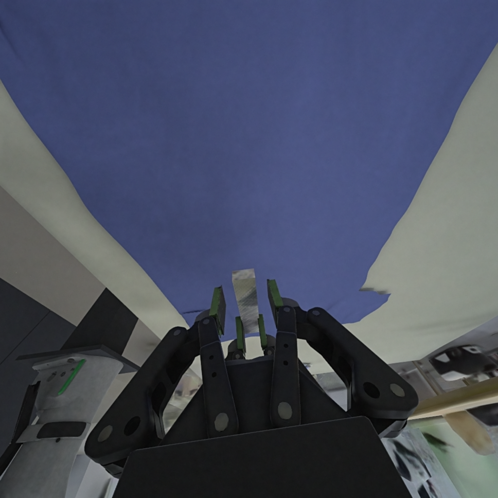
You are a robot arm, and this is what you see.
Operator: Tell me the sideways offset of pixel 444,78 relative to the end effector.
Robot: Right 21.1 cm.
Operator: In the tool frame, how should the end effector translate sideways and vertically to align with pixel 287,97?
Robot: Right 4.7 cm; up 17.9 cm.
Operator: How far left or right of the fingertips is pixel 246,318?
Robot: Right 0.2 cm.
